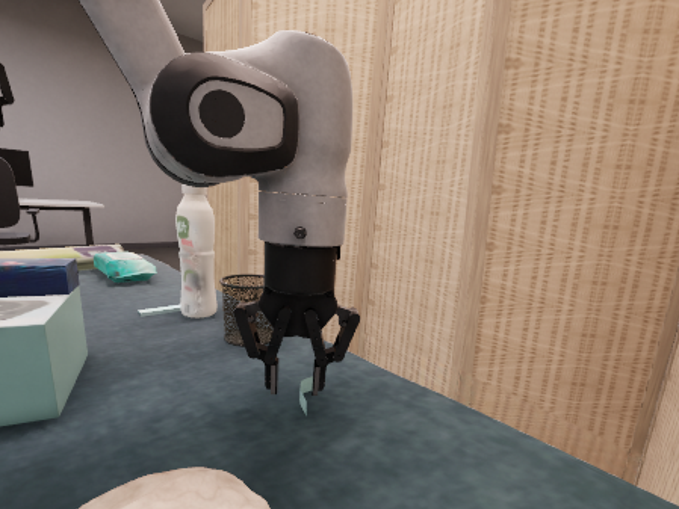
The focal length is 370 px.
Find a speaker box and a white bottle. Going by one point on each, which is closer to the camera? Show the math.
Speaker box: pixel (6, 373), depth ≈ 34.9 cm
White bottle: pixel (191, 245), depth ≈ 65.4 cm
Depths: 34.9 < 65.4
Closer: speaker box
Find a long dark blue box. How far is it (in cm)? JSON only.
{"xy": [0, 280], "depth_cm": 41.2}
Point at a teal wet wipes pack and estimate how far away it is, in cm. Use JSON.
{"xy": [127, 268], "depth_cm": 88.9}
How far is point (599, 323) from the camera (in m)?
0.943
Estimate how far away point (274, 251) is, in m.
0.358
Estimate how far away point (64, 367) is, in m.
0.404
